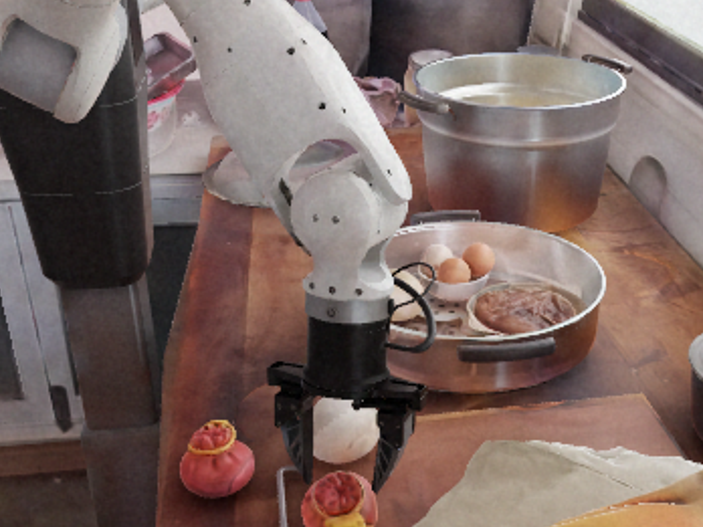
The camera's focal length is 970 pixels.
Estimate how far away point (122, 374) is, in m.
1.347
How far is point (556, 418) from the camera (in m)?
1.093
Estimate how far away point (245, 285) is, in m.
1.431
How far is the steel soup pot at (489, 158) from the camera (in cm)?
160.3
